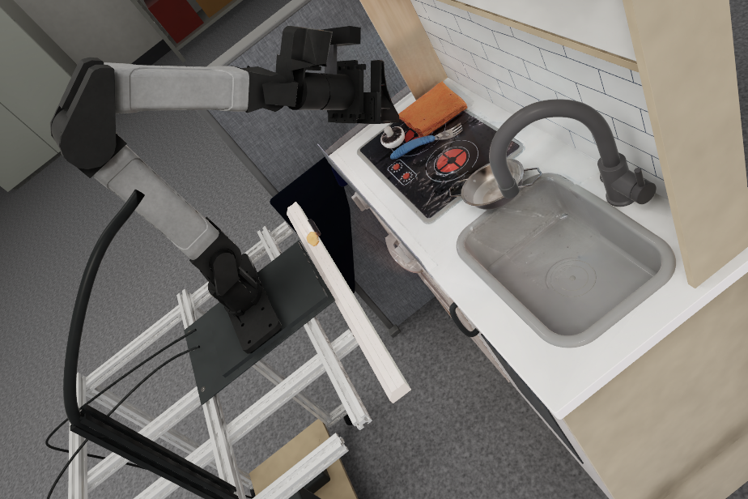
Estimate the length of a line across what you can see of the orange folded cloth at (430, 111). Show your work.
Physical size ≈ 10.1 cm
Opposite edges: (410, 127), (455, 93)
Apparent size = √((455 − 410)² + (127 − 93)²) = 56 px
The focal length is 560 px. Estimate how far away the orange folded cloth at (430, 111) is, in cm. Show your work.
Depth = focal length × physical size / apparent size = 560 × 10.1 / 56 = 101.0 cm
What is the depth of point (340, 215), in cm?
130.0
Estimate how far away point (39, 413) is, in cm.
214.4
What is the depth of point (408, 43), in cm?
102.4
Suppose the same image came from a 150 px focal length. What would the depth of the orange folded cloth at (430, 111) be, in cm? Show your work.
Depth = focal length × physical size / apparent size = 150 × 10.1 / 56 = 27.1 cm
